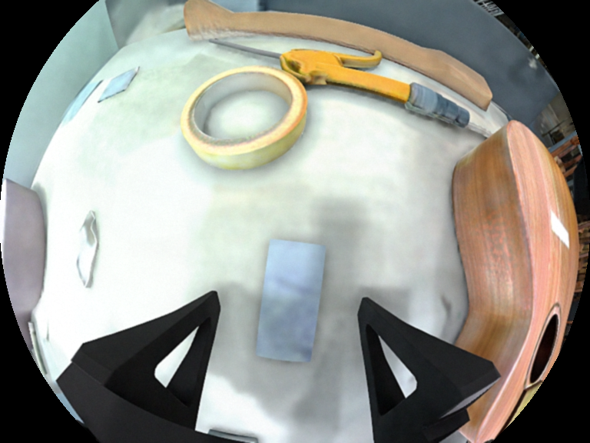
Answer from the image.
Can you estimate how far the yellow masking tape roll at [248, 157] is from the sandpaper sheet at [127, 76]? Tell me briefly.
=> roughly 11.1 in
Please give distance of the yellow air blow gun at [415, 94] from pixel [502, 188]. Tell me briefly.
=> My estimate is 4.3 in.
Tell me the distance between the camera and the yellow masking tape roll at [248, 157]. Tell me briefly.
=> Somewhere near 4.8 in.
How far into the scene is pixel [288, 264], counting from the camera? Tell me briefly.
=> Close to 4.7 in.
